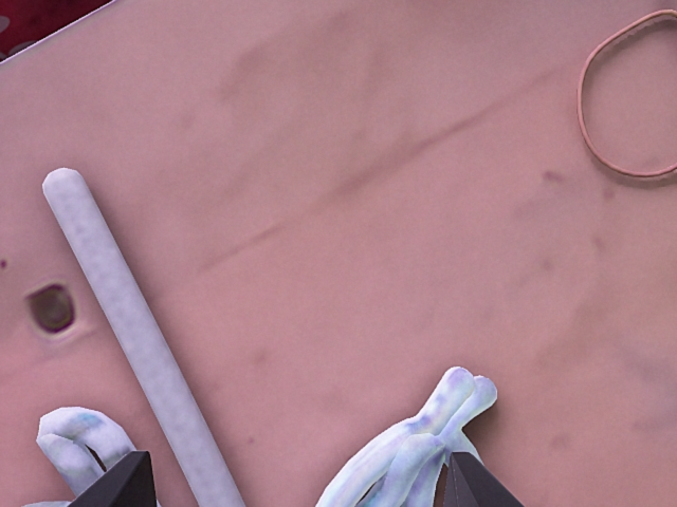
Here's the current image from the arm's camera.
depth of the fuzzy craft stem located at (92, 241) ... 4.8 inches
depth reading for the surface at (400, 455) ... 4.9 inches
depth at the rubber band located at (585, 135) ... 5.1 inches
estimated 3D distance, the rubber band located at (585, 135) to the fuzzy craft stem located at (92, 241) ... 3.7 inches
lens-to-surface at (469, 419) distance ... 4.9 inches
